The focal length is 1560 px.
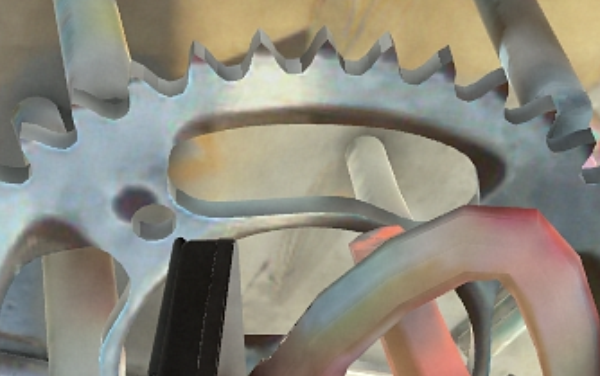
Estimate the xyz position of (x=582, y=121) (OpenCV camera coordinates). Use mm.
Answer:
(62, -15, 341)

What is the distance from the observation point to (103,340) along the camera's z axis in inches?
14.17

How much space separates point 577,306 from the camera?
15.2 cm

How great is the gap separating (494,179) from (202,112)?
66 mm

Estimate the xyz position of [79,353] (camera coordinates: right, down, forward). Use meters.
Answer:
(-0.059, 0.044, 0.423)

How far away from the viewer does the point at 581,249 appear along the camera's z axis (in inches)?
14.07

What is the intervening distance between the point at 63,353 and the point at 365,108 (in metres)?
0.14

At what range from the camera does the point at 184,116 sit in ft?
1.07

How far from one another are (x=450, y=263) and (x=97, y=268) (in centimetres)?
31.1

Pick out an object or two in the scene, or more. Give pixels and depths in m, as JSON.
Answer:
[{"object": "metal sprocket", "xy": [119, 132], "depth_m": 0.327}]

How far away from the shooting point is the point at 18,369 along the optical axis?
0.61m

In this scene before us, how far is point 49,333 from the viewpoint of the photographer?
1.432ft

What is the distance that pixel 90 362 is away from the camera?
0.42 m

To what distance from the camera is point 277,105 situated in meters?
0.33

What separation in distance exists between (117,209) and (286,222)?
3.7 cm
